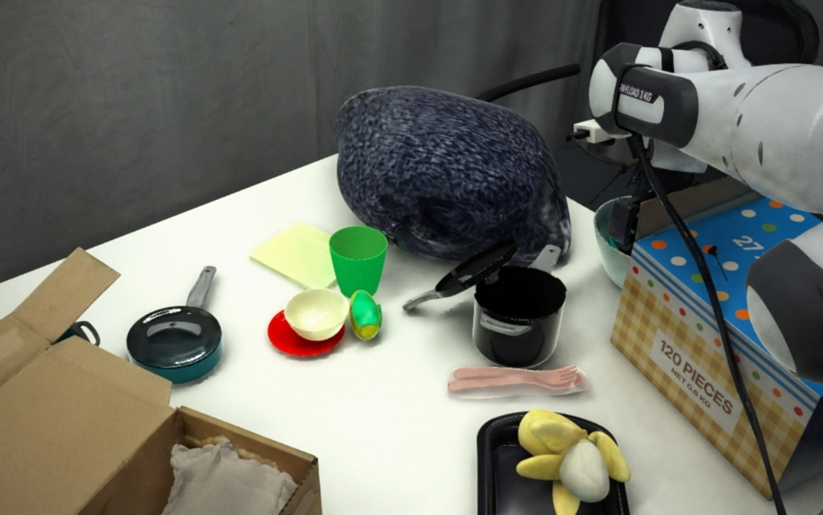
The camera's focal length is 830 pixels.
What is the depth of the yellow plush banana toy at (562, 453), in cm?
86.6
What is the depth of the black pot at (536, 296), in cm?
100.7
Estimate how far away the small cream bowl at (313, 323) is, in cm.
103.8
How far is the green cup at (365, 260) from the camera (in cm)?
110.1
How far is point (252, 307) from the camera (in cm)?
111.0
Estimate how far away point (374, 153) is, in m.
1.143
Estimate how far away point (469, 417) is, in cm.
97.2
